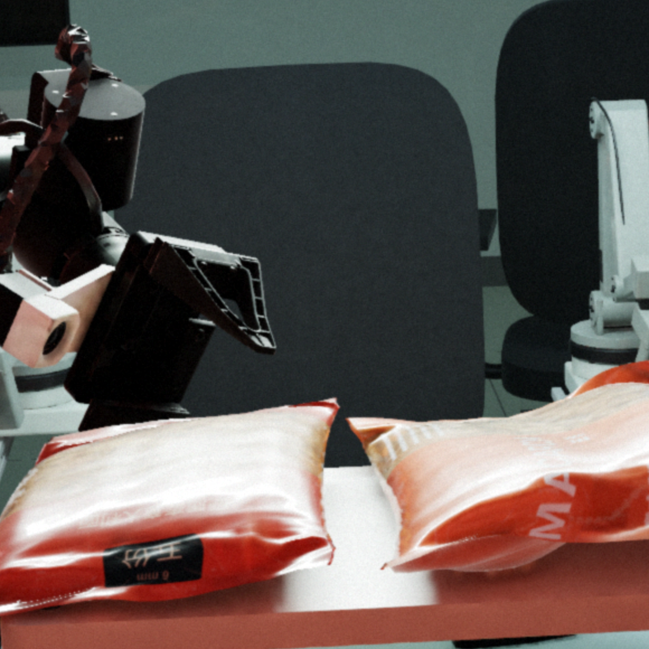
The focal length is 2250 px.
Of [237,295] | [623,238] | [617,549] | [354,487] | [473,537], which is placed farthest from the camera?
[623,238]

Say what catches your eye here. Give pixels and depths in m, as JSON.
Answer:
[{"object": "orange pasta bag", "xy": [595, 471], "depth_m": 0.915}, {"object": "red pasta bag", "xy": [120, 490], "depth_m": 0.968}]

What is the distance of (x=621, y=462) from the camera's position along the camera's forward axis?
92.3cm

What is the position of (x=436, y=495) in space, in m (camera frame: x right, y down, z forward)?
(0.047, 0.071, 0.931)

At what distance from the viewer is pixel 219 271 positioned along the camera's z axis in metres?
1.212

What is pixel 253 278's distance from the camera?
4.049ft

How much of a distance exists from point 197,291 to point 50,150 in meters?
0.110

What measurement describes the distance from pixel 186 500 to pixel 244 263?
0.306 meters

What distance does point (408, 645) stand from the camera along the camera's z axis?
179.1cm

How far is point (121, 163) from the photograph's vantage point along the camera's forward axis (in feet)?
4.131

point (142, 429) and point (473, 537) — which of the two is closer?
point (473, 537)

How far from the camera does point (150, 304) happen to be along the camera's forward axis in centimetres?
122.2

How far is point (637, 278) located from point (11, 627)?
1.324 meters

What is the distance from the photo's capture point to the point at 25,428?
2.301 meters

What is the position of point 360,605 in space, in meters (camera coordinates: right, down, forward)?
(0.015, 0.113, 0.904)

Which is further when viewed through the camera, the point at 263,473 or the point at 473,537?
the point at 263,473

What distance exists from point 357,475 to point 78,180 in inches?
10.34

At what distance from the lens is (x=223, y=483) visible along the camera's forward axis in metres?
0.956
